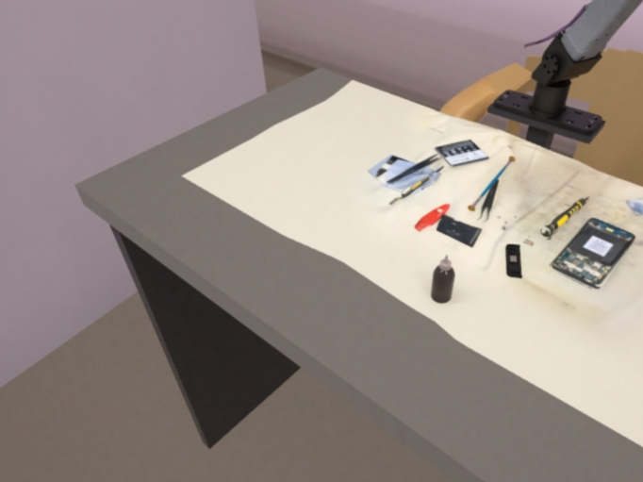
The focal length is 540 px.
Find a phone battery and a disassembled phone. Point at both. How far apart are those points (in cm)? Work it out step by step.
Phone battery: at (463, 157), depth ≈ 94.4 cm
Disassembled phone: at (594, 251), depth ≈ 76.8 cm
Offset in the image plane ≈ 23.0 cm
Depth offset = 94.4 - 76.8 = 17.6 cm
Distance = sqrt(offset in the image plane^2 + depth offset^2) = sqrt(23.0^2 + 17.6^2) = 29.0 cm
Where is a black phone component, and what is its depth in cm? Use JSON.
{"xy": [510, 260], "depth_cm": 75.5}
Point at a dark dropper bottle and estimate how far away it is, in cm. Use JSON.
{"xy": [442, 277], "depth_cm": 67.2}
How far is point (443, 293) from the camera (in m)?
0.69
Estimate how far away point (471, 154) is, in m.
0.95
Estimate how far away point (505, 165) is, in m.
0.92
